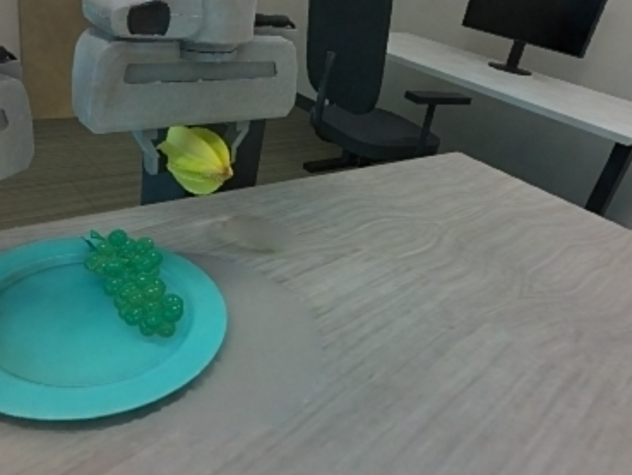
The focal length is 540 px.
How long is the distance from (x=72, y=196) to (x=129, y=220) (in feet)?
5.604

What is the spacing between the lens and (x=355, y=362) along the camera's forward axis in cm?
50.7

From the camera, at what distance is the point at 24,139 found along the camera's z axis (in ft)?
1.272

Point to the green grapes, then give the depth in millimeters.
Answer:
(137,306), 446 millimeters

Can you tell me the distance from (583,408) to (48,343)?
0.481 m

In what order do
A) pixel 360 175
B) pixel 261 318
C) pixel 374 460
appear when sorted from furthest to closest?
1. pixel 360 175
2. pixel 261 318
3. pixel 374 460

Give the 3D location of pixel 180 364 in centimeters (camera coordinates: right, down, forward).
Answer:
(-11.1, 10.3, 43.8)

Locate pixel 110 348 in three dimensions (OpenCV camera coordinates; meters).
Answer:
(-0.173, 0.093, 0.445)

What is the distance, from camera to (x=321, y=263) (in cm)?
64.8

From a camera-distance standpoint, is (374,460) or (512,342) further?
(512,342)

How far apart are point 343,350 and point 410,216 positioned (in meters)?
0.350

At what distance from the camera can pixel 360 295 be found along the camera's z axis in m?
0.605

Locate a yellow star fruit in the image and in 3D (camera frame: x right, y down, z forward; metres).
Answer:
(206, 153), at (-0.095, -0.073, 0.457)

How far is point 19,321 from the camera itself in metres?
0.449

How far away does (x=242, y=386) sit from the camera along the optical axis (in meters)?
0.450

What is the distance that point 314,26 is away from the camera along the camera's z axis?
2028mm

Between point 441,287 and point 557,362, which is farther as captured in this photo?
point 441,287

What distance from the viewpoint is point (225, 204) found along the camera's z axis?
2.392 feet

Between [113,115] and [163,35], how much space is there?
0.073m
